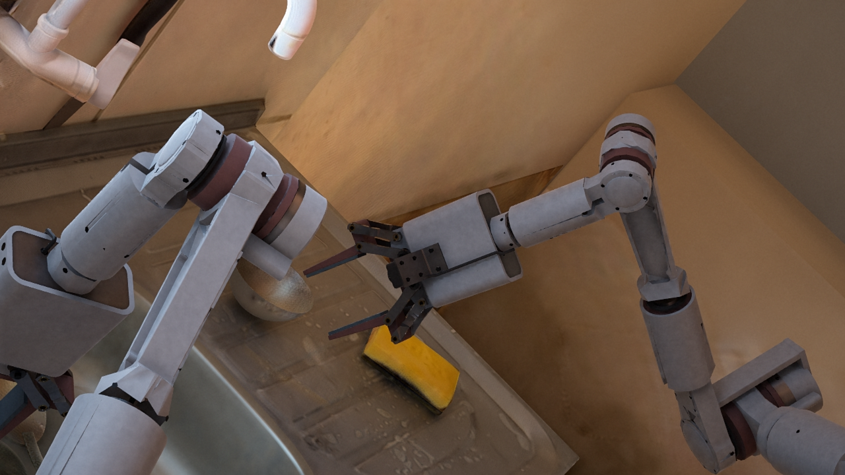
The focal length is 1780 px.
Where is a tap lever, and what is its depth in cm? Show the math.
Position in the image: (107, 74)
Edges: (91, 104), (128, 40)
Span in pixels = √((128 - 91)² + (104 - 40)²) = 74 px
True span ≈ 6.2 cm
Depth = focal length × true span / span in pixels = 1780 × 6.2 / 74 = 149.1 cm
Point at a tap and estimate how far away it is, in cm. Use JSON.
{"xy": [51, 69], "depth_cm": 140.6}
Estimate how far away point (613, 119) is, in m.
1.613
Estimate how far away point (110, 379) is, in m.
0.937
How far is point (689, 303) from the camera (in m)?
1.661
